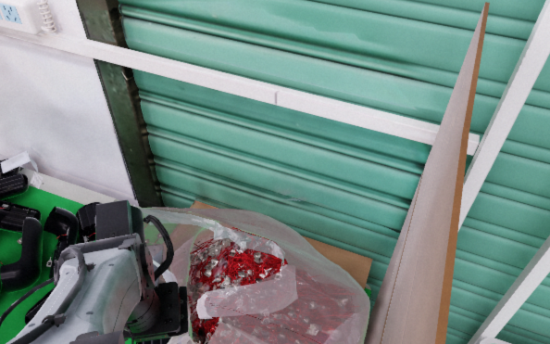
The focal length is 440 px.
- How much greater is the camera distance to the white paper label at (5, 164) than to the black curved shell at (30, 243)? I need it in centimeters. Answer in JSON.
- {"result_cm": 17.4}
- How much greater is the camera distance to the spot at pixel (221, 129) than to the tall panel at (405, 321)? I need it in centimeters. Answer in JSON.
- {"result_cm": 44.0}
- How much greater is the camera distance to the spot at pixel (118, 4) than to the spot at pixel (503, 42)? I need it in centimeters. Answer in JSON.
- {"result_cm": 16.9}
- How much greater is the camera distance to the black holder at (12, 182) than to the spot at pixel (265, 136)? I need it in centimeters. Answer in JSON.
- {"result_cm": 18.2}
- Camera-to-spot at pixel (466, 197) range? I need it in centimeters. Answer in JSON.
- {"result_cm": 56.2}
